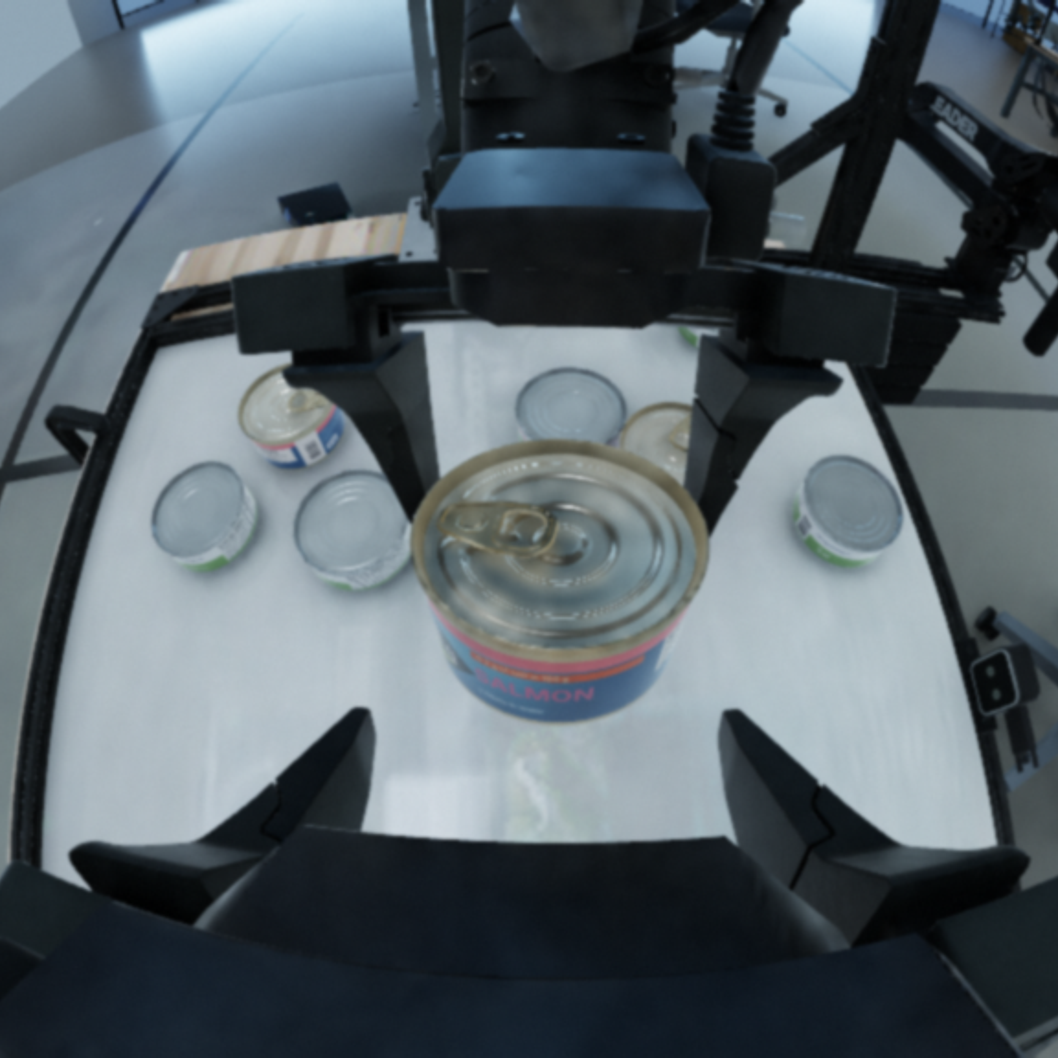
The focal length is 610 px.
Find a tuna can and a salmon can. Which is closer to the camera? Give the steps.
Tuna can: pixel (834, 520), depth: about 42.0 cm
Salmon can: pixel (533, 605), depth: about 15.9 cm
Comparison: 15.9 < 42.0
Closer to the camera: salmon can
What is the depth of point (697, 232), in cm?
8.6
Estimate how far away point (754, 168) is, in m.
0.084
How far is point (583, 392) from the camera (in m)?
0.473
